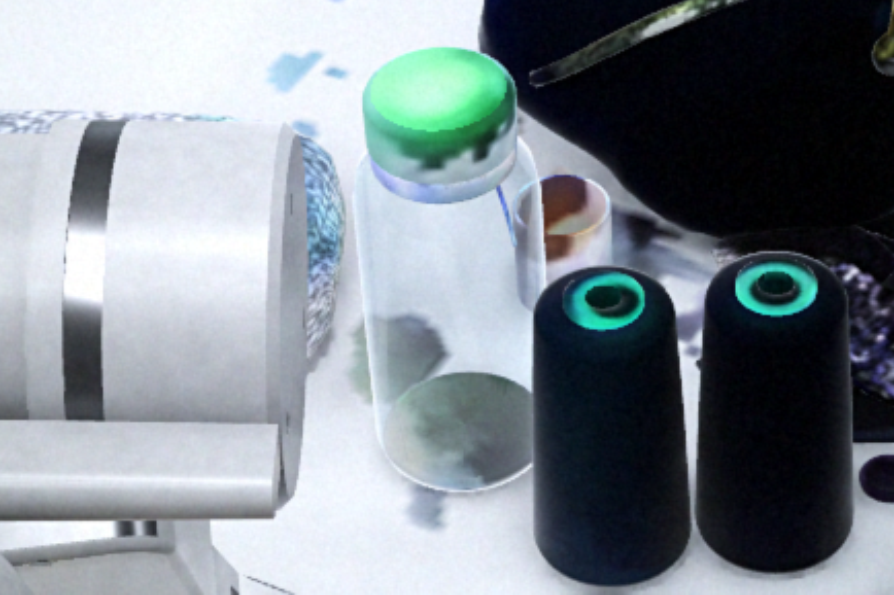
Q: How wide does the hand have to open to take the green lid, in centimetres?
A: 5.2 cm.
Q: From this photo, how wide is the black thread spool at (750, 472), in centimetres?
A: 5.3 cm.
